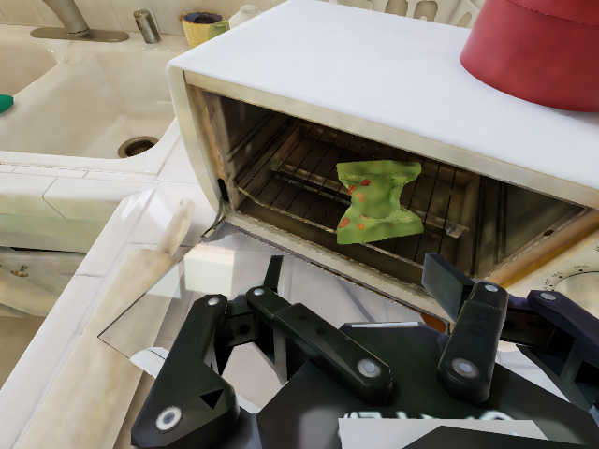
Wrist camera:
### How far does the wooden rolling pin at (109, 375) lie from the point of view of this shot?
20 cm

### How much deeper does the spot at (68, 121) sit in the image than the spot at (169, 81)?
46 cm

### What's the camera's distance to the spot at (50, 124)?
61 cm

### distance from camera to the spot at (68, 25)?
67 cm

### How much distance separates the camera from the spot at (4, 374)?
101 cm

### Of the two, the spot at (334, 262) and the spot at (476, 116), which one is farther back?
The spot at (334, 262)

